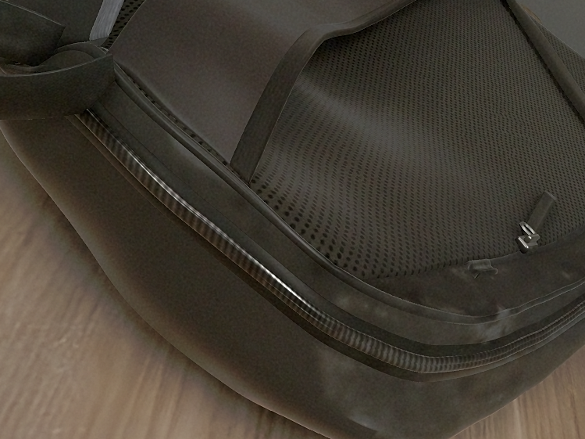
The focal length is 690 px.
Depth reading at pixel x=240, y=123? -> 214 mm
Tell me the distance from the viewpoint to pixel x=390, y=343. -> 221 mm
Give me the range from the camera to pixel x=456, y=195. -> 316 mm
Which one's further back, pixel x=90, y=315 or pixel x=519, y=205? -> Pixel x=519, y=205
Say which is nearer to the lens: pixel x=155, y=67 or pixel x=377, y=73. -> Pixel x=155, y=67
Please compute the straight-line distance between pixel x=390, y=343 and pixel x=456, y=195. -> 116 mm
